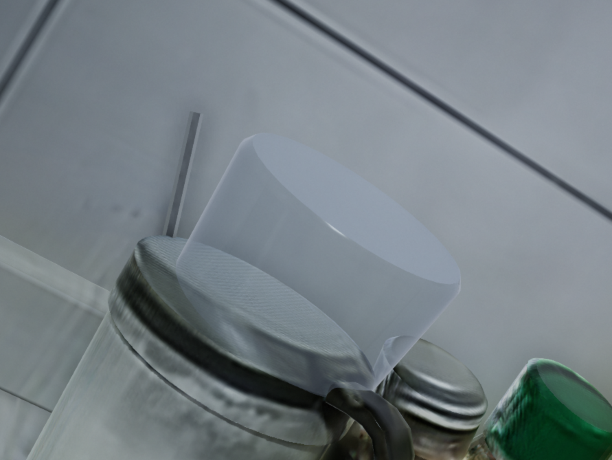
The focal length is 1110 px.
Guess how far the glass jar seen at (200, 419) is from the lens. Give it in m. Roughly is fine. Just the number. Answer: 0.28
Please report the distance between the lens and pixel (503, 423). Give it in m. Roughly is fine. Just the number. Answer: 0.35
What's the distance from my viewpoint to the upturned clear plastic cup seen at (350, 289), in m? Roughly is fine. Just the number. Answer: 0.27
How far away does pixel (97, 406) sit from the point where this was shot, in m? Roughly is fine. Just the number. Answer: 0.29
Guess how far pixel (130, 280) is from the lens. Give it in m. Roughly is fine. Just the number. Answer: 0.29
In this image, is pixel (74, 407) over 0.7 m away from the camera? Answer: no
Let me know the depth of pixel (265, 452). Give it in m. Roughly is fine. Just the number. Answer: 0.29
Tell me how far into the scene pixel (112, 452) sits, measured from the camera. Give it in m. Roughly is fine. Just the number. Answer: 0.29
